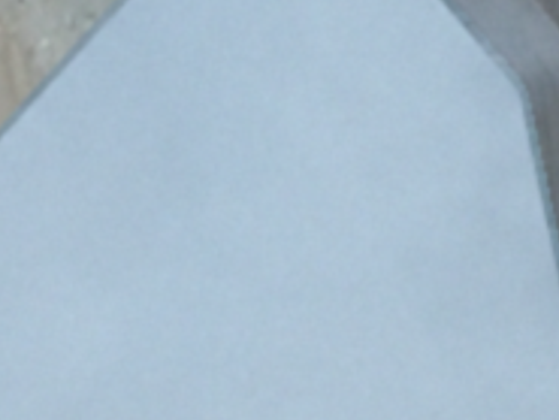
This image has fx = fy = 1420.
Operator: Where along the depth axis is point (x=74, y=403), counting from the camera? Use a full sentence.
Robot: The camera depth at point (x=74, y=403) is 36.9 centimeters.
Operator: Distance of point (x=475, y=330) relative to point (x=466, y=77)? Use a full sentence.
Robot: From point (x=466, y=77) to point (x=475, y=330) it is 5.2 centimeters.
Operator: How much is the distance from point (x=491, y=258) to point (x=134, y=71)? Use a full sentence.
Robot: Measured in 3D, the distance from point (x=491, y=258) to point (x=134, y=71) is 10.3 centimeters.
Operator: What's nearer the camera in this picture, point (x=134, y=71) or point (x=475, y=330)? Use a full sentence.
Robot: For point (x=134, y=71) versus point (x=475, y=330), closer to the camera is point (x=475, y=330).
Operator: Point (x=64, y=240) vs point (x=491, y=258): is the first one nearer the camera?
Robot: No
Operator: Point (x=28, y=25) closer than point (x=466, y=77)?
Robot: No
